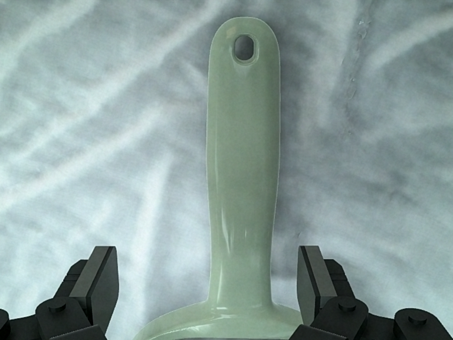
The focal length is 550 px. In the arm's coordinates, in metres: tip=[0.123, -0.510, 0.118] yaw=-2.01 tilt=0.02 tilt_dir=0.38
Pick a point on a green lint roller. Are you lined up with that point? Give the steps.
Green lint roller: pixel (239, 293)
Where the gripper would land: (214, 207)
Offset right in the image ~ 0.012 m
Offset up in the image ~ -0.020 m
Image right, in the arm's axes = (cos(yaw), sin(yaw)) = (cos(-2.01), sin(-2.01)) = (-0.425, -0.905)
Image up, in the arm's axes = (-sin(yaw), cos(yaw)) = (0.905, -0.425)
Move = offset right * image right + offset up * image up = 0.012 * (-0.425, -0.905) + (-0.020) * (0.905, -0.425) = (-0.023, -0.002) m
Goal = tip + move = (0.123, -0.510) + (-0.023, -0.002) = (0.100, -0.512) m
Length of the move = sqrt((-0.023)**2 + (-0.002)**2) = 0.023 m
Lined up (within 0.02 m)? 0.023 >= 0.02, so no
